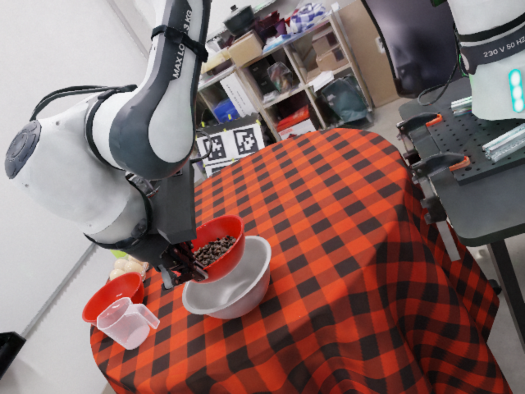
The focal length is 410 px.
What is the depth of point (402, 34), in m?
1.475
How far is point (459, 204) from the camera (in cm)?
68.8
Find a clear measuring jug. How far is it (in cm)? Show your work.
Pixel: (124, 331)
Endpoints: (109, 305), (144, 339)
Apparent size = √((144 - 109)² + (339 - 305)²) = 49 px
Physical size ≈ 11.0 cm
Depth = focal length × physical size / apparent size = 410 × 11.0 / 49 = 92.0 cm
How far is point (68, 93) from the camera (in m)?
0.496
